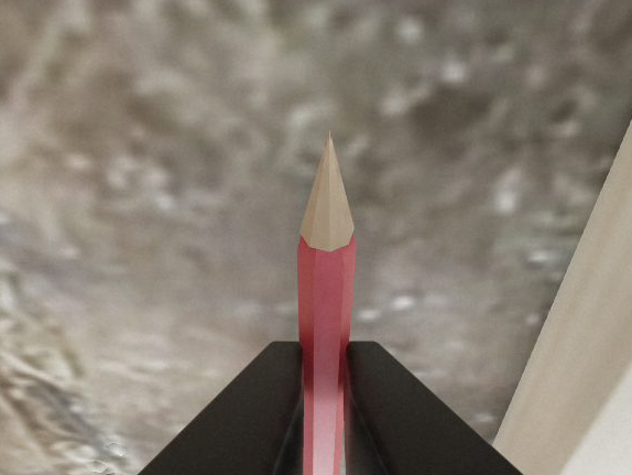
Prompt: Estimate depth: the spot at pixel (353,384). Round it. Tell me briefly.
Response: Maybe 0.08 m.

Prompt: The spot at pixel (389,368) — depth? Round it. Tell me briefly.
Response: 0.09 m from the camera.

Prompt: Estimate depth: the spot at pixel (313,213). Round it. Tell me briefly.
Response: Approximately 0.07 m.

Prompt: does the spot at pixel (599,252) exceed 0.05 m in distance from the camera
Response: Yep.

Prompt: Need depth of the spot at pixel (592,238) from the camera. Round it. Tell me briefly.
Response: About 0.09 m from the camera.

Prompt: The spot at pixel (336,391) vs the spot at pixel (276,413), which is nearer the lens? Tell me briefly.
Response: The spot at pixel (276,413), it seems.

